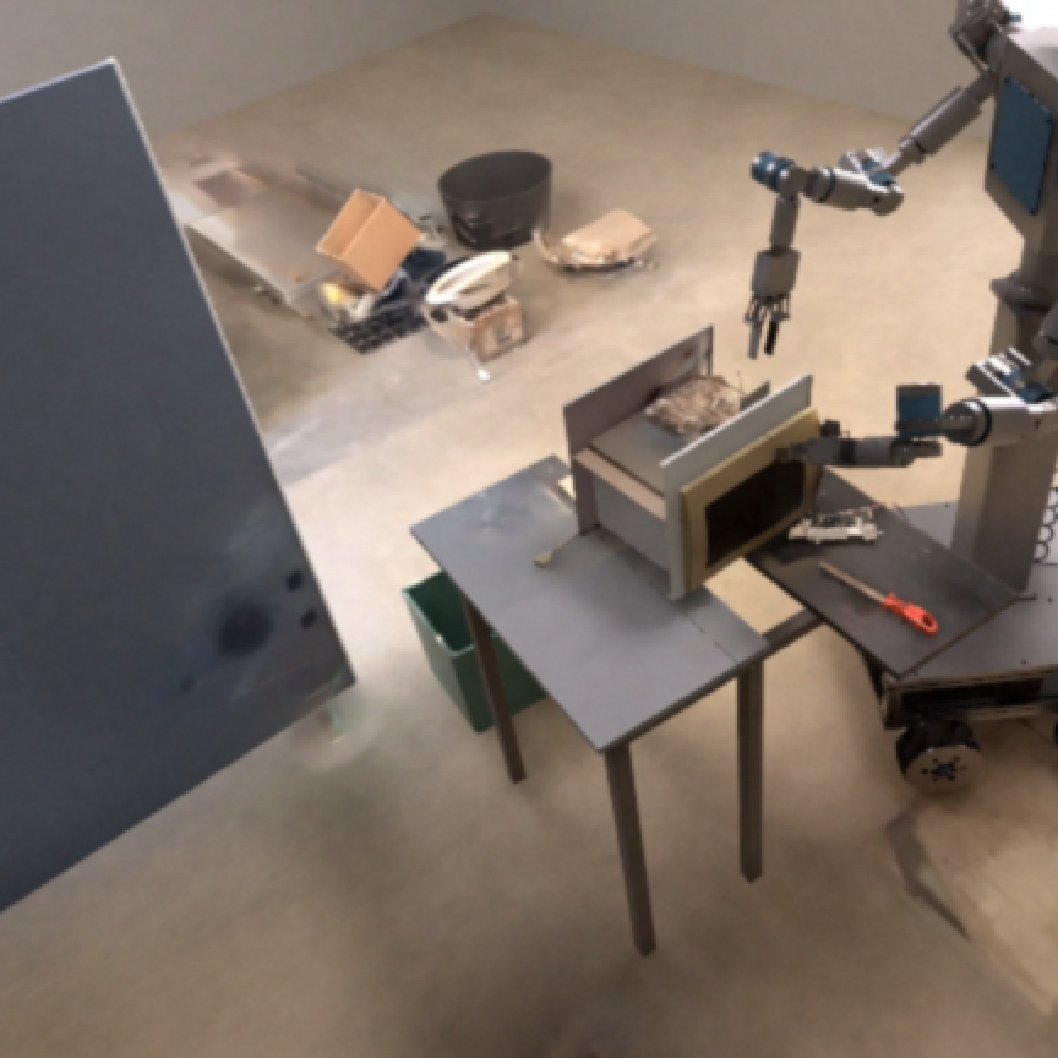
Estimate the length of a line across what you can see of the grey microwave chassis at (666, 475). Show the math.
Actual span ≈ 50.6 cm
Edge pixels: (578, 524), (810, 396)
Span in pixels = sqrt((810 - 578)^2 + (524 - 396)^2) = 265 px
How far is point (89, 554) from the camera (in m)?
2.252
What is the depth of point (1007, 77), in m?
1.800
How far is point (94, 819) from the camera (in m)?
2.605
